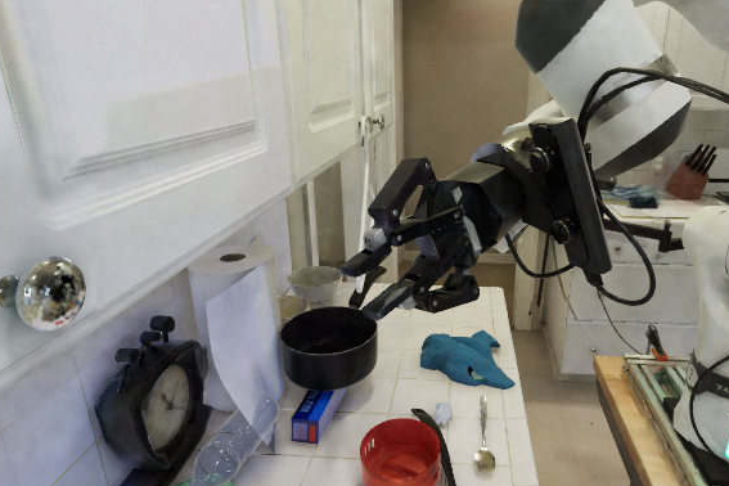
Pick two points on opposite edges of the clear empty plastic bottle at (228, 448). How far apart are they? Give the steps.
Physical span: about 6.2 cm
Endpoints: (213, 436), (244, 461)
Span in pixels = sqrt((244 - 213)^2 + (461 - 436)^2) = 40 px
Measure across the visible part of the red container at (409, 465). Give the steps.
Physical span: about 11.5 cm
Endpoints: (360, 465), (439, 465)
Span in pixels = 439 - 360 = 79 px
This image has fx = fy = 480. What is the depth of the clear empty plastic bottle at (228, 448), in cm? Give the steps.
Distance = focal length * physical span / span in pixels = 480 * 6.2 / 40 = 74.4 cm
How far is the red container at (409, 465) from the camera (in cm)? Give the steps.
Distance = focal length * physical span / span in pixels = 480 * 11.5 / 79 = 69.9 cm
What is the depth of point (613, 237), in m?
2.156
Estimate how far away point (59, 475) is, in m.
0.606
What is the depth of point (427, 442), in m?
0.773
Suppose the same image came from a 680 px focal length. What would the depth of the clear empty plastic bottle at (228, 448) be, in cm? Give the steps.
Distance = focal length * physical span / span in pixels = 680 * 6.2 / 40 = 105.4 cm
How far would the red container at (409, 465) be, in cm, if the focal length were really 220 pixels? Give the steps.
Distance = focal length * physical span / span in pixels = 220 * 11.5 / 79 = 32.0 cm
